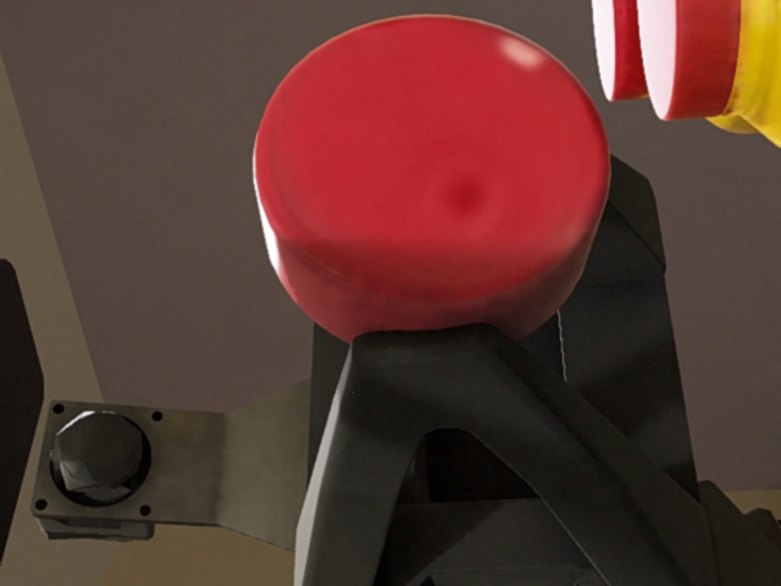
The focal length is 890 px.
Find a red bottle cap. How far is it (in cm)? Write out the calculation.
Position in the image: (471, 202)
Endpoints: (253, 181), (610, 176)
Size in pixels = √((610 - 253)² + (181 - 176)²) = 357 px
Real size ≈ 3.6 cm
Depth = focal length × real size / size in pixels = 890 × 3.6 / 357 = 9.0 cm
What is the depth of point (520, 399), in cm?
9.4
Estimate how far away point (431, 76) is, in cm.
9.7
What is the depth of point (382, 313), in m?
0.09
